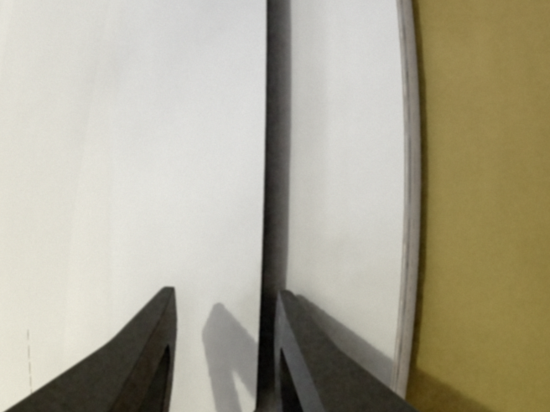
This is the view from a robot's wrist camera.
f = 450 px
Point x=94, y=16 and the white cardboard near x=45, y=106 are 55 millimeters apart.
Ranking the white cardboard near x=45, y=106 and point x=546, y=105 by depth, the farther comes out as the white cardboard near x=45, y=106.
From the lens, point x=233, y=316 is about 116 millimeters away.
